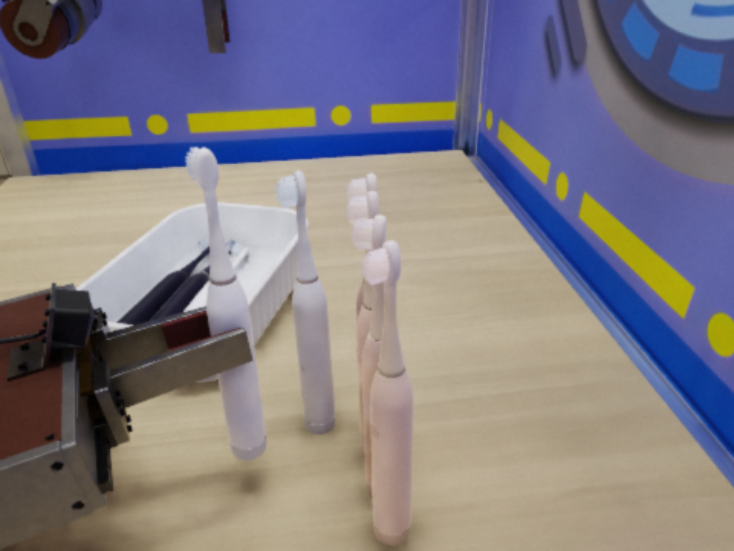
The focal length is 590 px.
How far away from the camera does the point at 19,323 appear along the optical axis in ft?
1.114

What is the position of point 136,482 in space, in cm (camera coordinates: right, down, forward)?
(-16.3, 14.7, 41.9)

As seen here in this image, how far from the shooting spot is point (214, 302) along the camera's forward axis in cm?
32.9

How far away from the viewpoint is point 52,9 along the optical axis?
0.737 meters

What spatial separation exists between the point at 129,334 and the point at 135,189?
0.621 metres

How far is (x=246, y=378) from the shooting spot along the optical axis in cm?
35.7

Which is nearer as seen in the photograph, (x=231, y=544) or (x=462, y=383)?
(x=231, y=544)

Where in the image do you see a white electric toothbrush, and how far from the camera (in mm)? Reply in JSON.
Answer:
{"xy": [239, 401], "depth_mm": 363}

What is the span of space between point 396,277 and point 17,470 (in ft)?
0.600

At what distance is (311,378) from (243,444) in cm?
6.7

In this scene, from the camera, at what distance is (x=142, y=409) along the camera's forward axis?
0.483m

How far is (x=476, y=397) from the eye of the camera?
48.5cm

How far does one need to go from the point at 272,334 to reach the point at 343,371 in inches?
3.55

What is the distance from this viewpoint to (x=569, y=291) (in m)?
0.620

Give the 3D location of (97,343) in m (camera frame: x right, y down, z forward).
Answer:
(-0.153, 0.039, 0.335)

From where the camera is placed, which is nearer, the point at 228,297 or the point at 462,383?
the point at 228,297

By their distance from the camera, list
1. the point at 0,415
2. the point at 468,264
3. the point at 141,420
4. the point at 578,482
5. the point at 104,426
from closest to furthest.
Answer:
the point at 0,415 → the point at 104,426 → the point at 578,482 → the point at 141,420 → the point at 468,264

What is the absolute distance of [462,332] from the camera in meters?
0.562
